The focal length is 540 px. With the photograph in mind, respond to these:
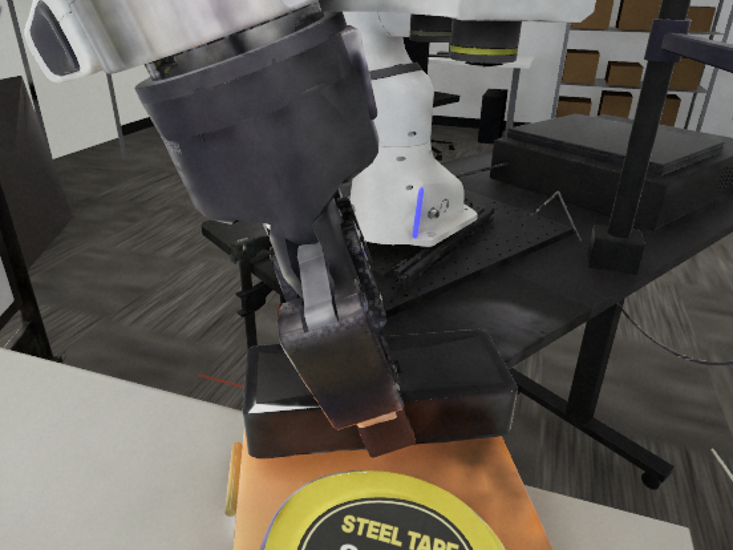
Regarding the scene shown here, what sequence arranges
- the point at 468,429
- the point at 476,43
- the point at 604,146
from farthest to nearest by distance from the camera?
the point at 604,146, the point at 468,429, the point at 476,43

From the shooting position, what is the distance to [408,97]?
0.712 m

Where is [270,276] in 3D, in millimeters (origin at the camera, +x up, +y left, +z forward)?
(-2, 143, 803)

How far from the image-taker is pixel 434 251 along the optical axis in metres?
0.800

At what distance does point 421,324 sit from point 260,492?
47.4 cm

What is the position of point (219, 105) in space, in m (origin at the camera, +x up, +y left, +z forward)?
(0.050, 0.043, 0.158)

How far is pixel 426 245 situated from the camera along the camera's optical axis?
789 mm

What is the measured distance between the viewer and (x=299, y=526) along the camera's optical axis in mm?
168

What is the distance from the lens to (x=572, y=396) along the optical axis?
171.6cm

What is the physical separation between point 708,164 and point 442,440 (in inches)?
41.08

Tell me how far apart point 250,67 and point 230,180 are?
0.037 m

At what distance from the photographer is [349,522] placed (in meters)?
0.169

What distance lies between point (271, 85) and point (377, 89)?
587 millimetres

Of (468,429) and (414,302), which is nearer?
(468,429)

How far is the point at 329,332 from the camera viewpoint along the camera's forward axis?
16.1 centimetres

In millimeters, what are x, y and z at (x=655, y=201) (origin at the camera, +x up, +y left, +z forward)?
(130, -508, 956)

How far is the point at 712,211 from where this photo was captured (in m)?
1.065

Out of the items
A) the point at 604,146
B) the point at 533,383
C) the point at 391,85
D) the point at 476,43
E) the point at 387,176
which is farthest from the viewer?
the point at 533,383

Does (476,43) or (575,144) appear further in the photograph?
(575,144)

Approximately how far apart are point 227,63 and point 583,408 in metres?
1.766

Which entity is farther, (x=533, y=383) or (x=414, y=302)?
(x=533, y=383)

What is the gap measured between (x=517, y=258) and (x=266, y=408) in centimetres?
69.7

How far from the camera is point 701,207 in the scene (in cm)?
108.3
